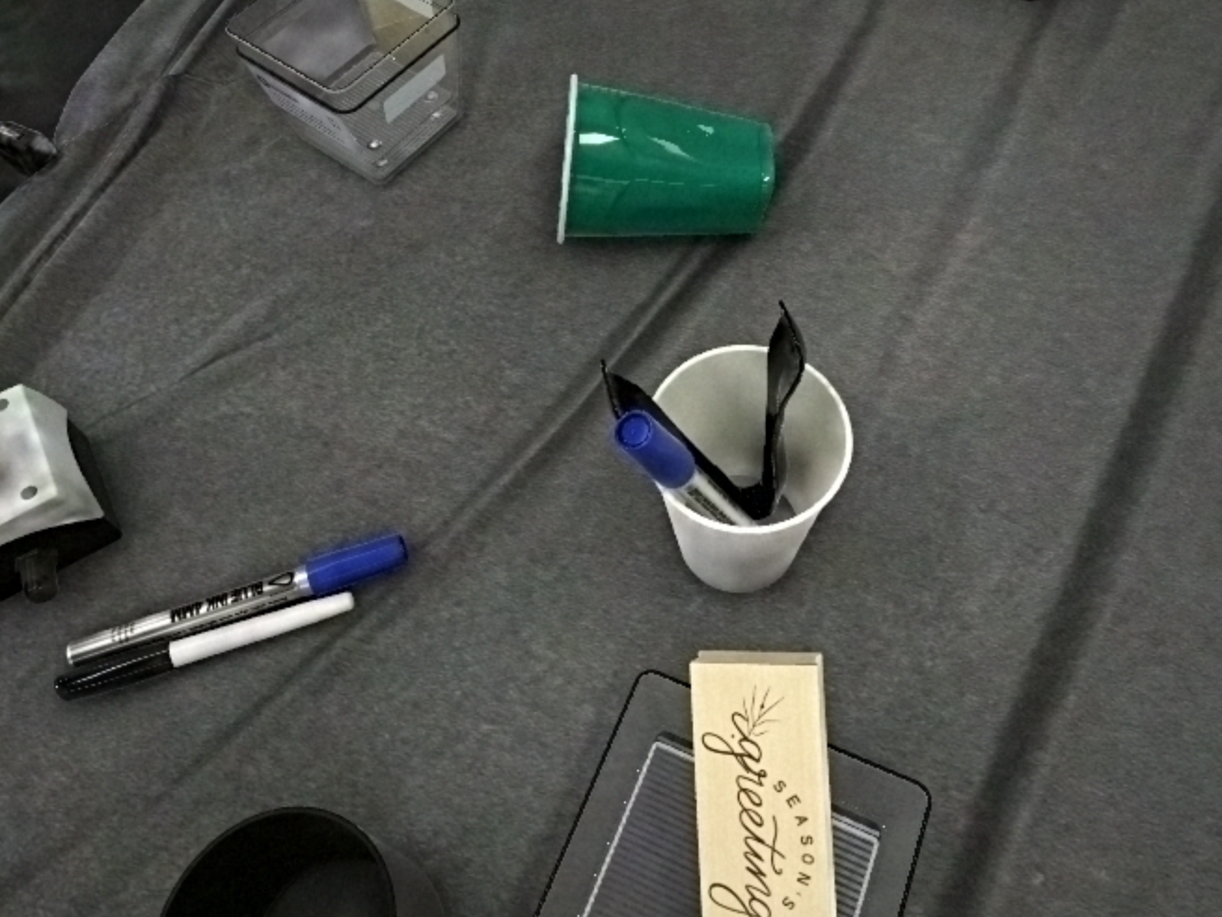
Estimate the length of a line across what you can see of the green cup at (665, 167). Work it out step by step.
Physical size ≈ 12.1 cm
Edges: (564, 159), (774, 176)
Size in the image = √((774 − 564)² + (176 − 159)²) = 211 px
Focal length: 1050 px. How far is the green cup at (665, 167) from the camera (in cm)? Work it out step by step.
Distance = focal length × physical size / size in the image = 1050 × 12.1 / 211 = 60.2 cm
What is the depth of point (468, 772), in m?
0.477
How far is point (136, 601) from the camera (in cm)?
52.6
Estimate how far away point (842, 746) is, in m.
0.478
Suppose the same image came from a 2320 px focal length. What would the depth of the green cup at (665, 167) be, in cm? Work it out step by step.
Distance = focal length × physical size / size in the image = 2320 × 12.1 / 211 = 133.0 cm
